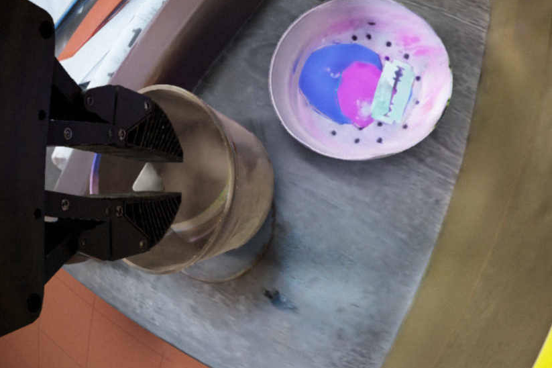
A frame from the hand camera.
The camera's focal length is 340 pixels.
<question>Determine the left-right offset of the dark brown bar seen at (x=210, y=22) from the fingertips. Report lengths in cm. Roughly is fine.</question>
<answer>2cm right</answer>
<question>Along the approach axis only, how far from the fingertips to the pink dish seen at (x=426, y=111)? Report lengths in cm. Roughly is fine.</question>
<answer>Roughly 2cm</answer>
<question>From the fingertips, how would one move along the gripper's axes to arrive at the razor blade? Report lengths in cm. Roughly is fine.</question>
<answer>15cm right; 6cm up; 3cm forward</answer>
<question>wrist cam: the dark brown bar seen at (x=210, y=22) above or below the jaws' center line, how far
Report lengths in cm. Roughly is fine.</question>
<answer>11cm up</answer>
